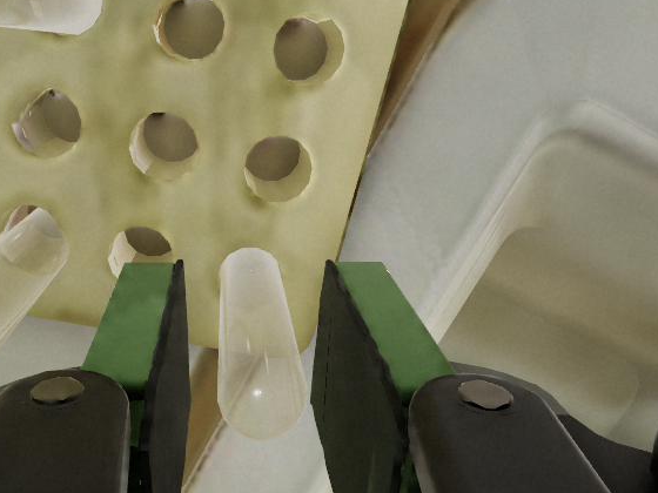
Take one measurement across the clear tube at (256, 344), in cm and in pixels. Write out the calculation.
True size ≈ 1.1 cm
Endpoints: (218, 344), (296, 344)
Size in pixels = 296 - 218 = 78 px
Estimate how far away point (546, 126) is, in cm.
14.8
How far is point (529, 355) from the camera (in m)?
0.434
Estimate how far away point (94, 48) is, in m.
0.117
